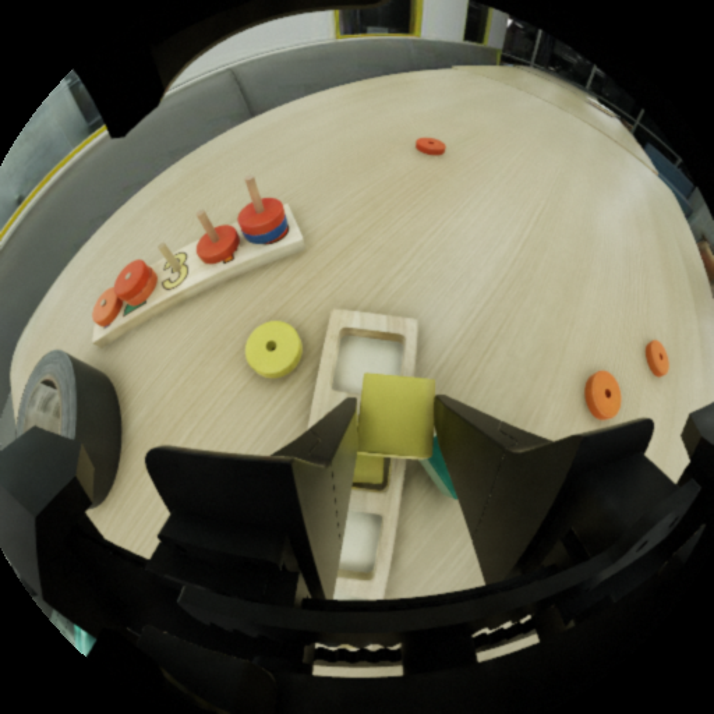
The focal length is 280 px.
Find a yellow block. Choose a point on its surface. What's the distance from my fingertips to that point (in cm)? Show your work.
Where the fingertips would meet: at (392, 409), depth ≈ 11.0 cm
Yellow block: at (396, 431), depth ≈ 10.2 cm
Forward = object depth − fingertip depth = 10.2 − 11.0 = -0.8 cm
Right of the fingertips ≈ 0.1 cm
Down from the fingertips ≈ 0.7 cm
Distance = √(forward² + right² + down²) = √((-0.8)² + 0.1² + 0.7²) = 1.1 cm
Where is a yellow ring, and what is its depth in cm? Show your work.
Position in the image: (274, 368)
Opposite edges: (253, 370), (294, 329)
Size in pixels = √((294 − 253)² + (370 − 329)²) = 58 px
Actual size ≈ 3.6 cm
Depth = focal length × actual size / size in pixels = 280 × 3.6 / 58 = 17.4 cm
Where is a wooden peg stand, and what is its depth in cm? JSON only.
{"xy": [186, 276], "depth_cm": 18.8}
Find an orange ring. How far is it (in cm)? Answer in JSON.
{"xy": [603, 409], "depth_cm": 14.2}
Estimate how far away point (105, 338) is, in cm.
17.6
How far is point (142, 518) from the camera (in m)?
0.133
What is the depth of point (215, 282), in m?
0.195
